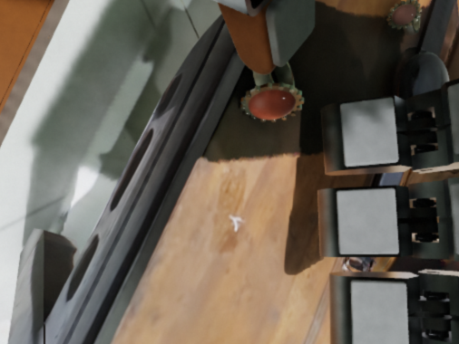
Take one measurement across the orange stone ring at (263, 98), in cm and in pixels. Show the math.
Physical span ≈ 2.3 cm
Edges: (241, 104), (296, 88)
Apparent span = √((296 - 241)² + (104 - 88)²) = 57 px
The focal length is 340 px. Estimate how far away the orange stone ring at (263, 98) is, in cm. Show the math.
Depth = focal length × physical span / apparent span = 340 × 2.3 / 57 = 13.7 cm
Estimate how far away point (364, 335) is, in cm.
12.4
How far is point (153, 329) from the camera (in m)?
0.128
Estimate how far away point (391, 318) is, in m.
0.122
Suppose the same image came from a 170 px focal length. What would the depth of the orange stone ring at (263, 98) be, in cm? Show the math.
Depth = focal length × physical span / apparent span = 170 × 2.3 / 57 = 6.9 cm
